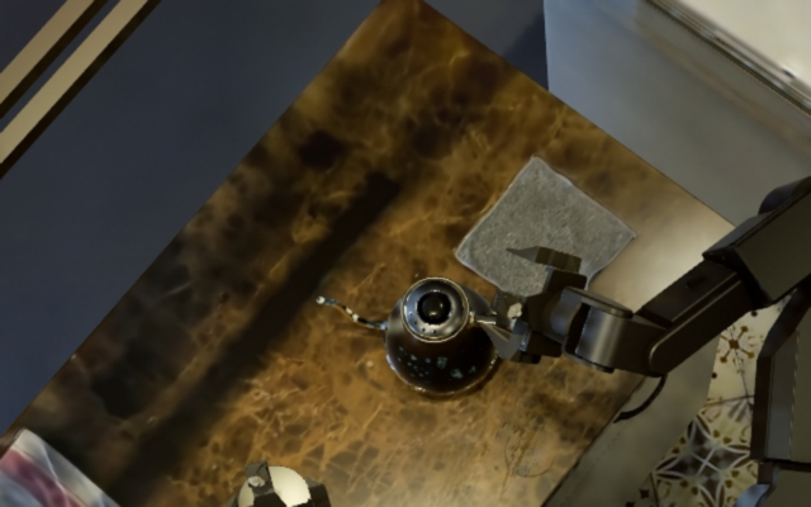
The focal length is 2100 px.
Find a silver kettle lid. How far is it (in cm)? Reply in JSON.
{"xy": [446, 312], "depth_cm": 272.7}
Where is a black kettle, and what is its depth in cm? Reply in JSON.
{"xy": [470, 359], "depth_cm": 278.6}
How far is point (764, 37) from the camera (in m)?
3.146
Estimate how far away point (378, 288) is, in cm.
292.1
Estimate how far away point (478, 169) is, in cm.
296.2
